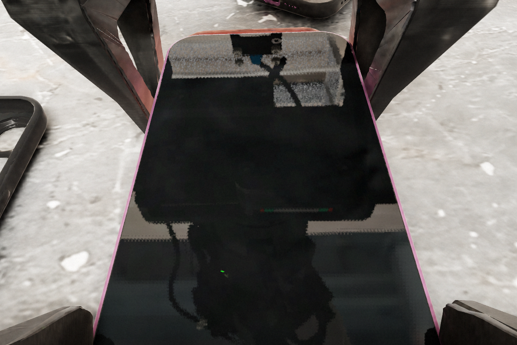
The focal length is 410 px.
Operator: Give the straight-line distance between the black phone case seen at x=333, y=6 and the tool tip.
Robot: about 19.8cm
